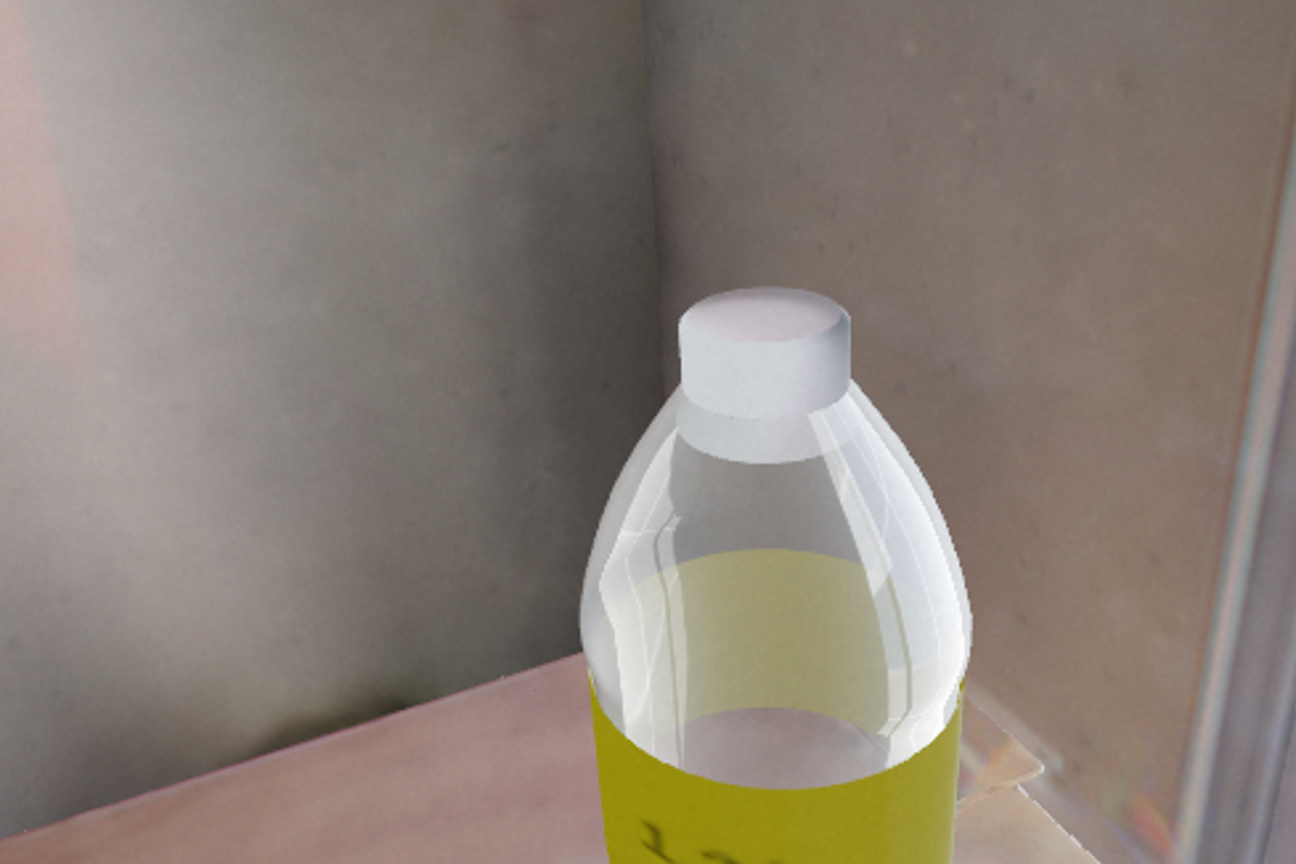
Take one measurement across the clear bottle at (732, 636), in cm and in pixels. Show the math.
Actual span ~ 7.0 cm
Endpoints: (581, 636), (969, 636)
Span in pixels = 969 - 581 = 388 px
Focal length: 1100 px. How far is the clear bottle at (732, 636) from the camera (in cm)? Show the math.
Depth = focal length * actual span / span in pixels = 1100 * 7.0 / 388 = 19.8 cm
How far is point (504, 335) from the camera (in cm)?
117.7
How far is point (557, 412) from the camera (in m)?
1.235
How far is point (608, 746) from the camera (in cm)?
21.3
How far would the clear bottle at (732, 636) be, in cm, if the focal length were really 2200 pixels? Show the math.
Depth = focal length * actual span / span in pixels = 2200 * 7.0 / 388 = 39.7 cm
